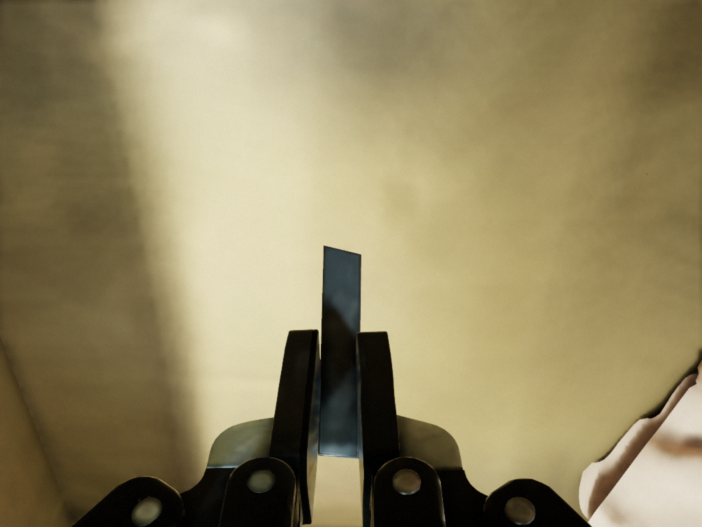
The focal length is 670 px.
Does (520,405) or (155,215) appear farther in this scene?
(520,405)

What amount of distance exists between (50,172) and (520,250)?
0.16 meters

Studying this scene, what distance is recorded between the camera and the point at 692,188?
0.728ft

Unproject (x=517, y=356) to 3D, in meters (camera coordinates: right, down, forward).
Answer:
(0.067, 0.037, 0.267)

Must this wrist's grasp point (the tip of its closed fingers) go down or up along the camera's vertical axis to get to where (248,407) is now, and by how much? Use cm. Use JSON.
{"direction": "down", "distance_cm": 3.8}

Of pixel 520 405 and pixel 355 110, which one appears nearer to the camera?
pixel 355 110

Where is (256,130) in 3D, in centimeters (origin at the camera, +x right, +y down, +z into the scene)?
(-3.0, -4.3, 21.5)

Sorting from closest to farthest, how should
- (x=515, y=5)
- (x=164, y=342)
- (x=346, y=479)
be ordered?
(x=515, y=5)
(x=164, y=342)
(x=346, y=479)

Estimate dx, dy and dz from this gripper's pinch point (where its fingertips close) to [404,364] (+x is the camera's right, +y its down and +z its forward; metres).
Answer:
(0.024, 0.017, 0.111)

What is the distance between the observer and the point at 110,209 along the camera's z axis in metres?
0.23

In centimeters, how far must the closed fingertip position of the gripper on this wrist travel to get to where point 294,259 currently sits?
8.9

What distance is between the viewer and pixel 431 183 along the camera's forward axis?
0.22m

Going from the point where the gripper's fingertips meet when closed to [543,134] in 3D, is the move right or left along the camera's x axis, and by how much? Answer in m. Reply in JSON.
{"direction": "right", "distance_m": 0.063}

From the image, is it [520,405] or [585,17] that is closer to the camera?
[585,17]

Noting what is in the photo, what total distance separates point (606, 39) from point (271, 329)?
0.15 meters

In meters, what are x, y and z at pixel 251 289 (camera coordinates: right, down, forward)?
(-0.037, 0.010, 0.250)

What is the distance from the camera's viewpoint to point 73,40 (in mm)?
200

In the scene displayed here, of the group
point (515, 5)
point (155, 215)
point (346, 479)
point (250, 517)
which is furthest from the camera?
point (346, 479)

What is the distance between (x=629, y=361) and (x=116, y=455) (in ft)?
0.75

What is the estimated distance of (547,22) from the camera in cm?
19.2

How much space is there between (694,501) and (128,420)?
231 millimetres

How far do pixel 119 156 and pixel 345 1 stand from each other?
0.09 m

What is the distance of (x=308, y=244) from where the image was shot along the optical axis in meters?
0.24

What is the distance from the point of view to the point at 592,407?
11.19 inches

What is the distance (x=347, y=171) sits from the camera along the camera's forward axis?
222mm

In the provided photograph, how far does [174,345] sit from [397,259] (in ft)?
0.32

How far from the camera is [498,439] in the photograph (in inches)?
11.64
